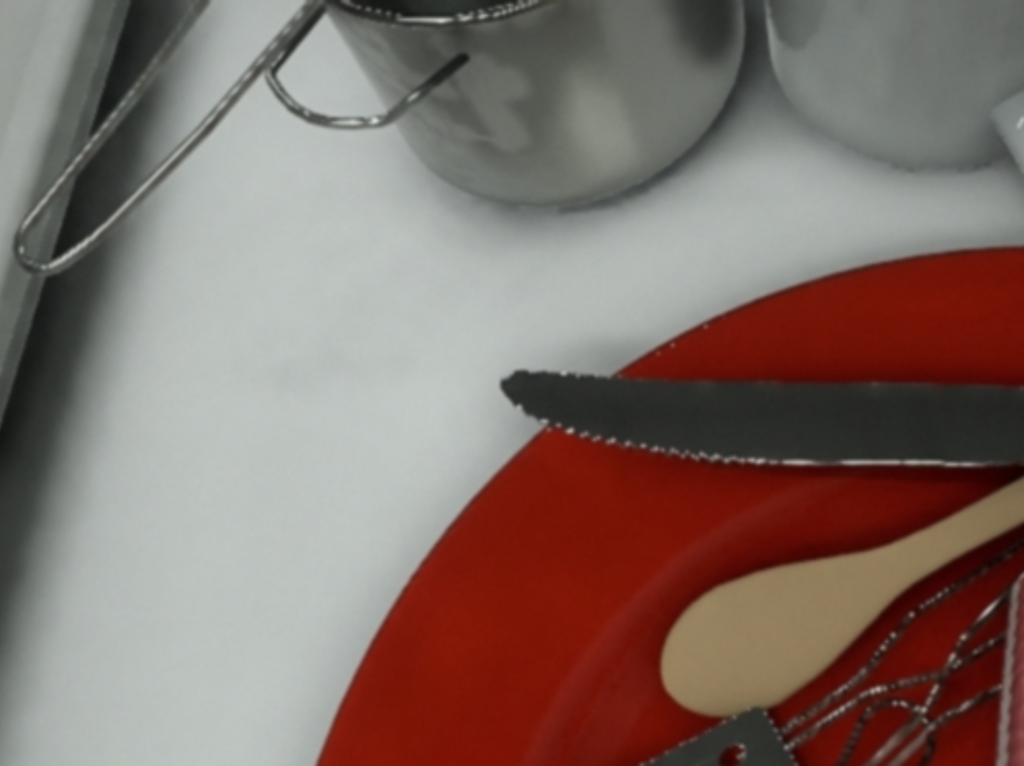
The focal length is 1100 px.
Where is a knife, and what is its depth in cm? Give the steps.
Location: (891, 425)
Edge pixels: (903, 383), (903, 465)
Apparent size = 465 - 383 = 82 px
True size ~ 1.6 cm
Distance = focal length * true size / apparent size = 1100 * 1.6 / 82 = 21.5 cm
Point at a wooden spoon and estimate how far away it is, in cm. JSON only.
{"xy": [748, 629], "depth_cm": 20.6}
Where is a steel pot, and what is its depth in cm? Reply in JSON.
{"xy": [666, 77], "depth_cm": 22.8}
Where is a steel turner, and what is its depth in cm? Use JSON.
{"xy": [761, 738], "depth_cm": 20.2}
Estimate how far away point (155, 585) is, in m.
0.24
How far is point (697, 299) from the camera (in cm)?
24.4
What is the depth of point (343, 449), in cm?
24.7
